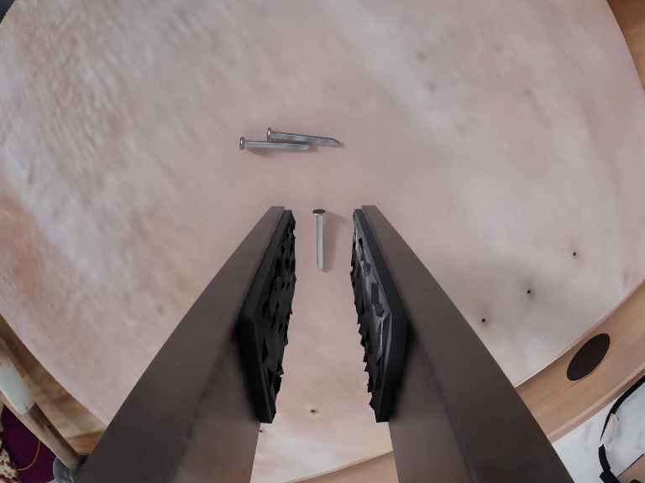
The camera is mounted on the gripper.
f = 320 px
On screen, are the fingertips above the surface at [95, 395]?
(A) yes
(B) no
(A)
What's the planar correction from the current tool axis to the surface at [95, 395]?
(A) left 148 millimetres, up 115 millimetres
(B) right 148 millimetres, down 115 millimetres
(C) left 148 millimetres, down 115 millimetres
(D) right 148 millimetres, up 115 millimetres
(C)
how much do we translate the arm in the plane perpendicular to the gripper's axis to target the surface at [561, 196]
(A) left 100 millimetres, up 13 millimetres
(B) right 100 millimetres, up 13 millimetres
(B)
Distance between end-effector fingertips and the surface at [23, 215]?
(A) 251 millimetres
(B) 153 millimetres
(B)
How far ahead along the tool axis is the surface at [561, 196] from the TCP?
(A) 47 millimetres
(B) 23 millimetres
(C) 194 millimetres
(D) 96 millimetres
(B)
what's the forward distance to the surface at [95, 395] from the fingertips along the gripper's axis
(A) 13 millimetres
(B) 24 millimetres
(B)
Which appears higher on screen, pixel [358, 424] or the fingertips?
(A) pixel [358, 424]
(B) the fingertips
(B)
